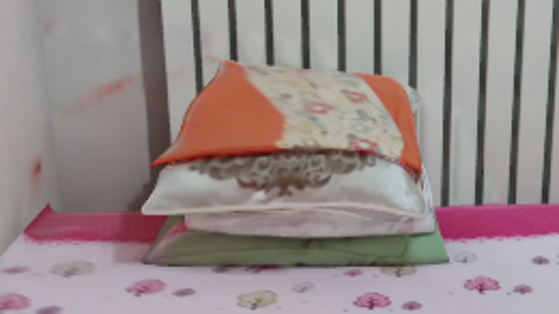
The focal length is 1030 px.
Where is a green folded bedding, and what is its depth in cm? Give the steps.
Pixel: (418, 248)
Endpoints: (155, 241), (442, 241)
Span in pixels = 442 - 155 = 287 px
Real span ≈ 56.5 cm
Distance from the camera = focal length × real span / span in pixels = 1030 × 56.5 / 287 = 202.8 cm
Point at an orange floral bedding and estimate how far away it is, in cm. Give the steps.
Pixel: (308, 112)
Endpoints: (185, 112), (414, 118)
Span in pixels = √((414 - 185)² + (118 - 112)²) = 229 px
Real span ≈ 47.0 cm
Distance from the camera = focal length × real span / span in pixels = 1030 × 47.0 / 229 = 211.4 cm
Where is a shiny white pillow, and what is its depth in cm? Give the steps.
Pixel: (291, 183)
Endpoints: (157, 180), (419, 184)
Span in pixels = √((419 - 157)² + (184 - 180)²) = 262 px
Real span ≈ 49.4 cm
Distance from the camera = focal length × real span / span in pixels = 1030 × 49.4 / 262 = 194.2 cm
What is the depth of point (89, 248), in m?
2.095
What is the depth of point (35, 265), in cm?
197.1
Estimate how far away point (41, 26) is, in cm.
234.5
